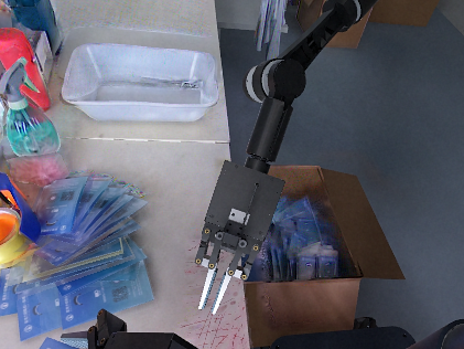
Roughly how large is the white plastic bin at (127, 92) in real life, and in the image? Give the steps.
True size ≈ 33.6 cm
Opposite edges: (64, 82), (217, 82)
Size in pixels = 217 − 64 = 153 px
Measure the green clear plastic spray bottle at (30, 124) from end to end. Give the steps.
True size ≈ 9.2 cm
Opposite edges: (27, 107), (36, 155)
Size in pixels = √((36 − 27)² + (155 − 107)²) = 49 px
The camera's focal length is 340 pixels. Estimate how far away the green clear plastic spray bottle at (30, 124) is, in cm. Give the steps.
Depth = focal length × true size ÷ size in pixels = 340 × 9.2 ÷ 49 = 63.8 cm
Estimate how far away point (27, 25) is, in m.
0.842
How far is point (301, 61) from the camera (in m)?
0.545
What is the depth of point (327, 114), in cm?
223.9
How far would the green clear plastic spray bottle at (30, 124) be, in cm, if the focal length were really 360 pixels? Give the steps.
Depth = focal length × true size ÷ size in pixels = 360 × 9.2 ÷ 49 = 67.6 cm
